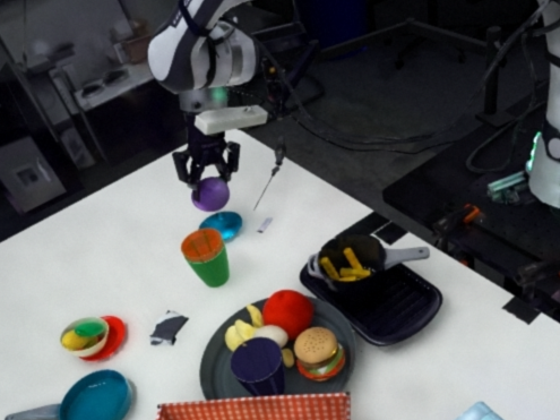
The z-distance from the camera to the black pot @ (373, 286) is 85.6 cm.
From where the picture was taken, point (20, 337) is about 103.0 cm away.
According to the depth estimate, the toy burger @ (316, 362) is 77.5 cm from the camera.
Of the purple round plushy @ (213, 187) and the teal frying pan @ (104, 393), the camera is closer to the teal frying pan.
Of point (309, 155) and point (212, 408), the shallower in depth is point (212, 408).
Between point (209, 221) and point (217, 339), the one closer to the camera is point (217, 339).
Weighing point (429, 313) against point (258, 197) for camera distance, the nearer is point (429, 313).
